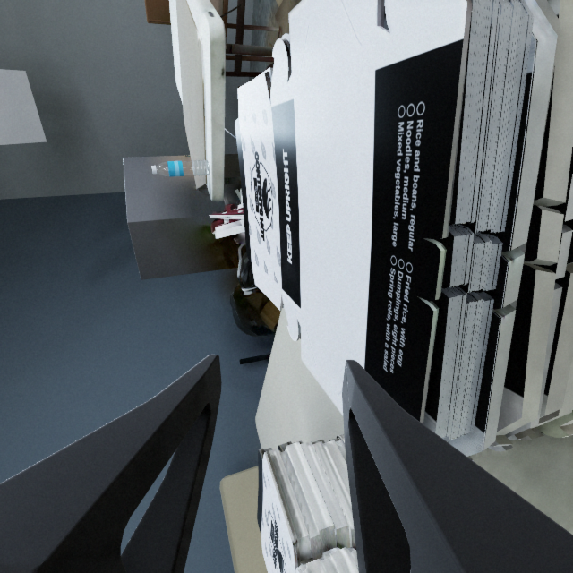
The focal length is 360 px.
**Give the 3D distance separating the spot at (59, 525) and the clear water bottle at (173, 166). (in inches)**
Around 55.6 inches.

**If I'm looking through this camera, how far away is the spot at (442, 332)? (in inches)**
The camera is 6.2 inches from the spot at (442, 332).

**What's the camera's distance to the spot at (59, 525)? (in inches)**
The spot at (59, 525) sits about 1.7 inches away.

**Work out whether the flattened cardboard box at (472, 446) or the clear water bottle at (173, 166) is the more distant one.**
The clear water bottle is the farther one.

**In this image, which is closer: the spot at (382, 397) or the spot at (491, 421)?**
The spot at (382, 397) is in front.

